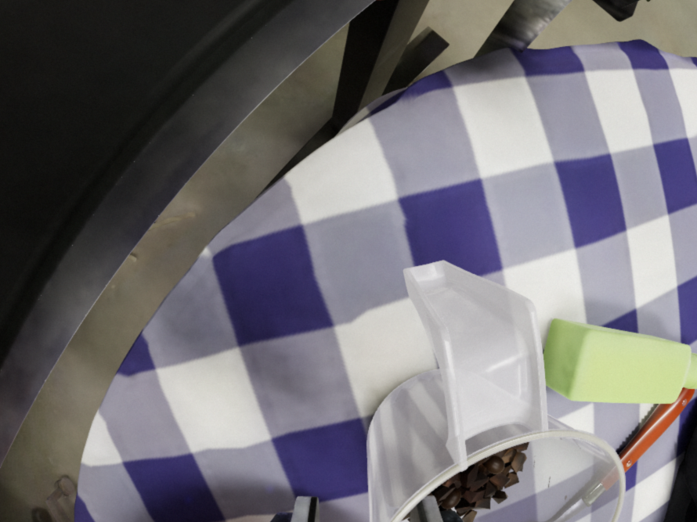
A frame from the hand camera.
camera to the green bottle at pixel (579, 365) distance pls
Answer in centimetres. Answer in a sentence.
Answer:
The range from the camera to the green bottle at pixel (579, 365) is 14.6 cm.
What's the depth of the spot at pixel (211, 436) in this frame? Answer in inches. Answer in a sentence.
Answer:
The depth of the spot at pixel (211, 436) is 6.5 in.
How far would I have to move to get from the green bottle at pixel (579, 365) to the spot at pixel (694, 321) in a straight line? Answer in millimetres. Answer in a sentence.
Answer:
A string stretched from the green bottle at pixel (579, 365) to the spot at pixel (694, 321) would measure 130 mm.
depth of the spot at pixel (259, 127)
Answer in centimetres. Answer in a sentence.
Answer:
The spot at pixel (259, 127) sits 87.7 cm from the camera.
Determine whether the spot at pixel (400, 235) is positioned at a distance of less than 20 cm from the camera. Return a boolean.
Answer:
true
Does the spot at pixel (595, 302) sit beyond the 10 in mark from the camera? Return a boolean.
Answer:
false
